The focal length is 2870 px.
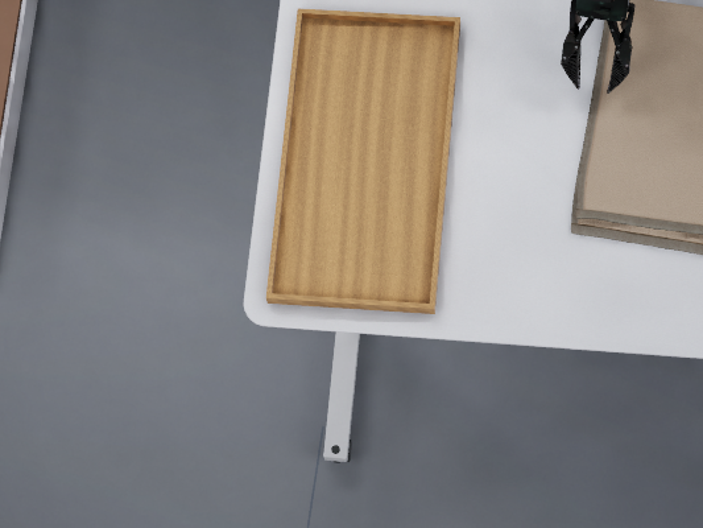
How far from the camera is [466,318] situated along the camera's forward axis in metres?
4.408

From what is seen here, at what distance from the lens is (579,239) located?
443.9cm

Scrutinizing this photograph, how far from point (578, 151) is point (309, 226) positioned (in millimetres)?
437

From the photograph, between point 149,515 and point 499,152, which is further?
point 149,515

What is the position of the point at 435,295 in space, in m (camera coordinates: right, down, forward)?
(0.129, 0.048, 4.406)

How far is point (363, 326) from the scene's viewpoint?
14.488ft

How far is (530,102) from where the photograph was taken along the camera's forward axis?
4.524 m

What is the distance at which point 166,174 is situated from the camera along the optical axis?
5.374 meters

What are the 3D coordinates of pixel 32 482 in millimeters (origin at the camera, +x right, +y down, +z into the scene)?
(-577, 394, 5193)

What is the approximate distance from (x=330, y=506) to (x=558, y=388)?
0.463 meters

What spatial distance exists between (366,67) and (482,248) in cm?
35.6

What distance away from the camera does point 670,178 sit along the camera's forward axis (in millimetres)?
4454

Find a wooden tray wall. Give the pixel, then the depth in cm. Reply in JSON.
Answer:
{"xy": [273, 255], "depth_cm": 444.0}

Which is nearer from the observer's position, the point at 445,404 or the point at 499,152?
the point at 499,152

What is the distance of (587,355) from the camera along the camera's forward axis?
520.1cm

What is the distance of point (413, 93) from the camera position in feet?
14.878

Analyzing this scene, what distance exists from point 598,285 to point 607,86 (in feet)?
1.083

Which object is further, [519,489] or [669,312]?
[519,489]
